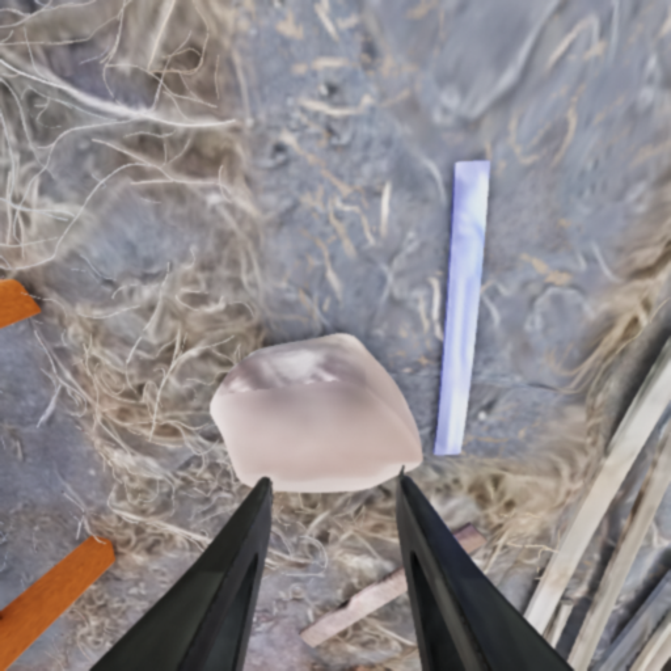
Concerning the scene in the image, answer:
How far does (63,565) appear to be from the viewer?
10.20 inches

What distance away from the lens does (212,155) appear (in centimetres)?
19.9

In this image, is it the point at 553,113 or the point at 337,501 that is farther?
the point at 337,501

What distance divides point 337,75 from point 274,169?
0.260 feet

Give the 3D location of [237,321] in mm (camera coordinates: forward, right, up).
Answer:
(222, -86, 12)

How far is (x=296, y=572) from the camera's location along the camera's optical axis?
293mm

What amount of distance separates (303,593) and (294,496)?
151mm

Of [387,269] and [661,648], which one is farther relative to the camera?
[661,648]

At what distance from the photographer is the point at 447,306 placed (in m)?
0.22

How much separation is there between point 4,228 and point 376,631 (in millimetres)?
556

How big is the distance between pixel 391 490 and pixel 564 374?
20.5 cm

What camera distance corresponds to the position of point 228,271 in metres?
0.22

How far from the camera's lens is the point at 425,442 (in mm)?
260

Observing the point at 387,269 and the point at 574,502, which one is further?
the point at 574,502

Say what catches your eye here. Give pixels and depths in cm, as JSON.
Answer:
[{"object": "pink rounded block", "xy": [306, 437], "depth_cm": 19.2}]

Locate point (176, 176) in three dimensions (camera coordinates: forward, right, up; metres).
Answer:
(0.205, -0.129, 0.129)

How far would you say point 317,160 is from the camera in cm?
19.9

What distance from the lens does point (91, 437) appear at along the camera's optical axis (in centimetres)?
26.3
